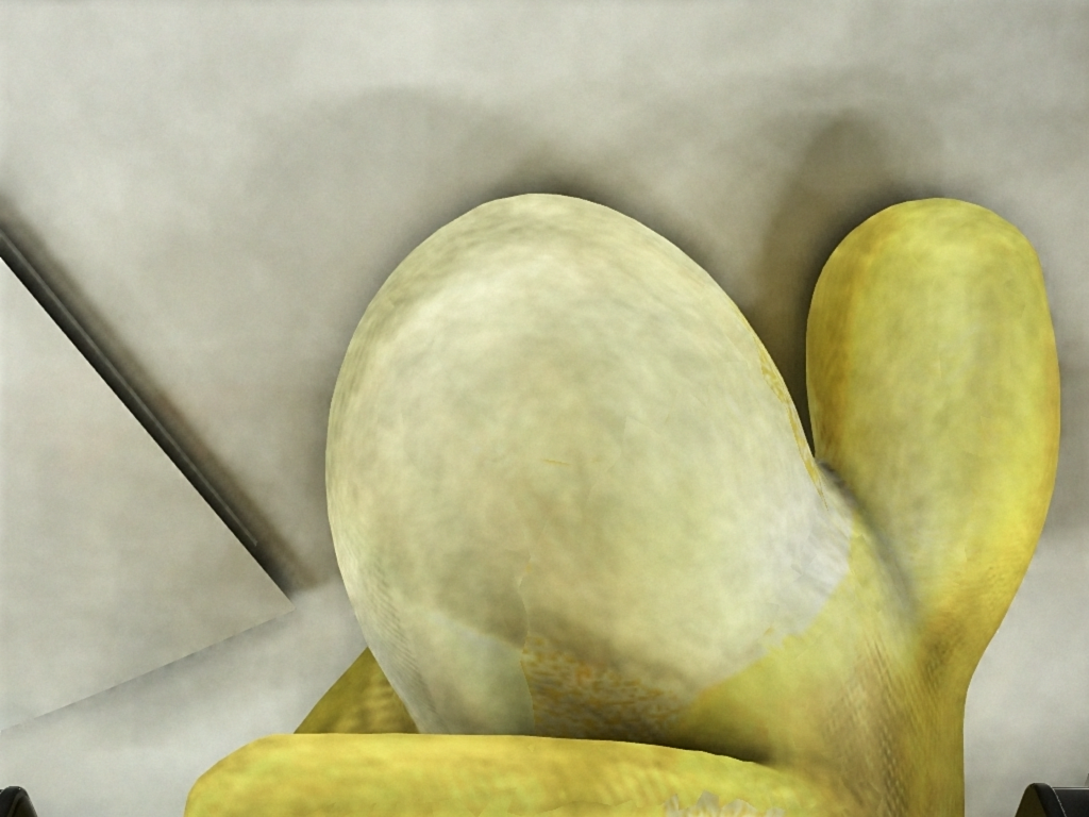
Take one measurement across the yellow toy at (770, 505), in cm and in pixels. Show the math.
Real size ~ 5.9 cm
Edge pixels: (327, 505), (1049, 505)
Size in pixels = 1049 - 327 = 722 px
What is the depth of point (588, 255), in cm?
9.2
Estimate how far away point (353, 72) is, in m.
0.109
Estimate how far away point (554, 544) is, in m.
0.087
